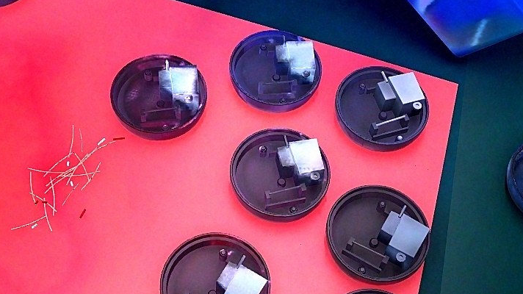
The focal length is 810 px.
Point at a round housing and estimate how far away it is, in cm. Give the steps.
Location: (280, 189)
Opposite edges: (229, 175), (330, 175)
Apparent size = 330 − 229 = 101 px
Actual size ≈ 6.4 cm
Depth = focal length × actual size / apparent size = 810 × 6.4 / 101 = 51.3 cm
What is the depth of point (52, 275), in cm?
48.0
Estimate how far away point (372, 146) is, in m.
0.532
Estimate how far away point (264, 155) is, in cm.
52.7
